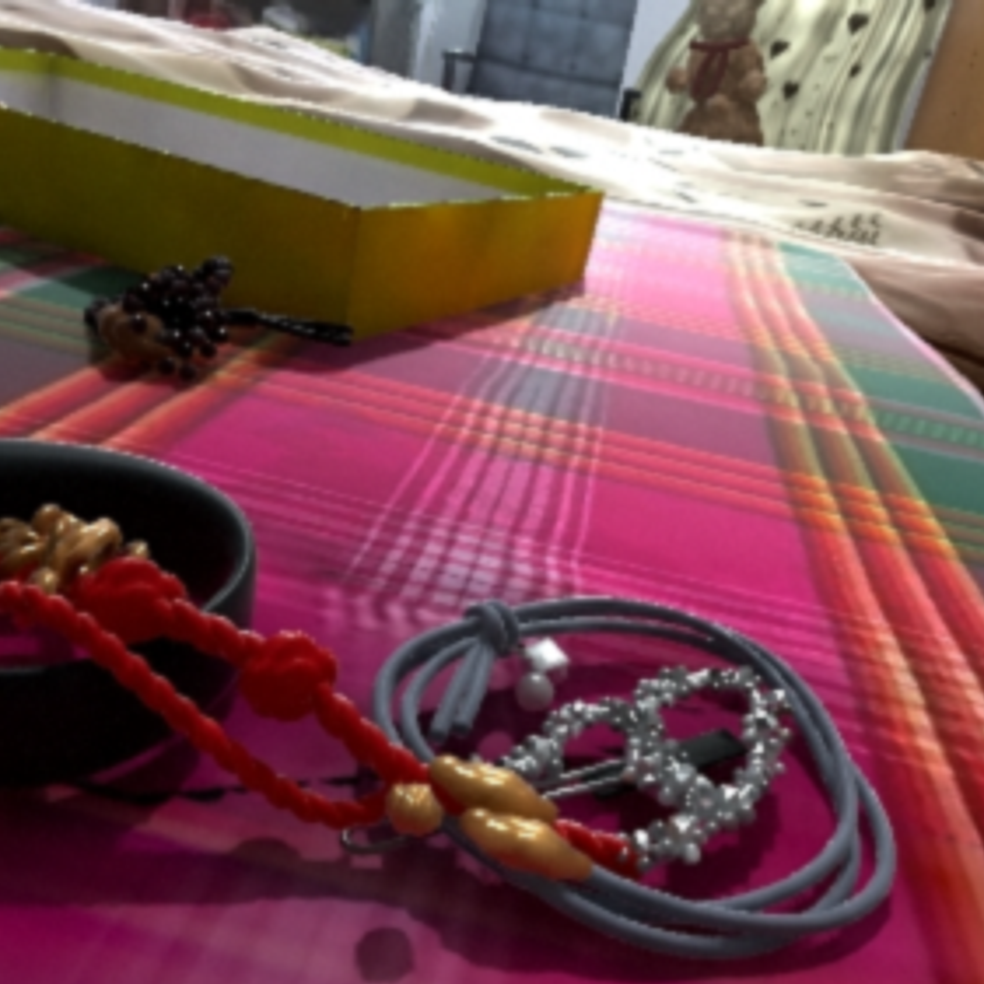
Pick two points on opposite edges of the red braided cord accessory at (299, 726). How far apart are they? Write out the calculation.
True size ≈ 1.4 cm
Edges: (256, 794), (339, 665)
Size in the image = √((339 − 256)² + (794 − 665)²) = 153 px
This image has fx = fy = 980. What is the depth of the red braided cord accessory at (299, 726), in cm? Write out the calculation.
Depth = focal length × true size ÷ size in the image = 980 × 1.4 ÷ 153 = 9.0 cm
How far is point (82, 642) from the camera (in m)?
0.088
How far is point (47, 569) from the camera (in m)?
0.098
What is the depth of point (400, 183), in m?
0.394
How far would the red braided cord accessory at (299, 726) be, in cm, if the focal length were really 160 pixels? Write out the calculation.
Depth = focal length × true size ÷ size in the image = 160 × 1.4 ÷ 153 = 1.5 cm
